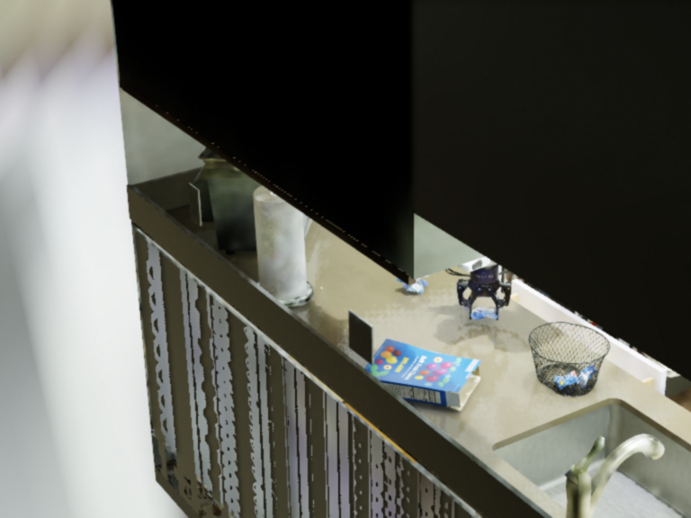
**depth of the blue cardboard box near (439,374)
Options: 344 cm | 180 cm**
344 cm

**Depth reading at the black mesh bin near (542,378)?
Options: 232 cm | 352 cm | 153 cm | 535 cm**
352 cm

**Say the depth of the spot at (377,301).
Options: 389 cm | 38 cm | 179 cm | 82 cm**
389 cm

**Looking at this photo, what's the depth of the spot at (264,497)?
Options: 781 cm | 1497 cm | 2871 cm | 407 cm**
407 cm

**The spot at (685,163) is how far from the camera?
Options: 558 cm | 355 cm | 878 cm | 226 cm**
226 cm

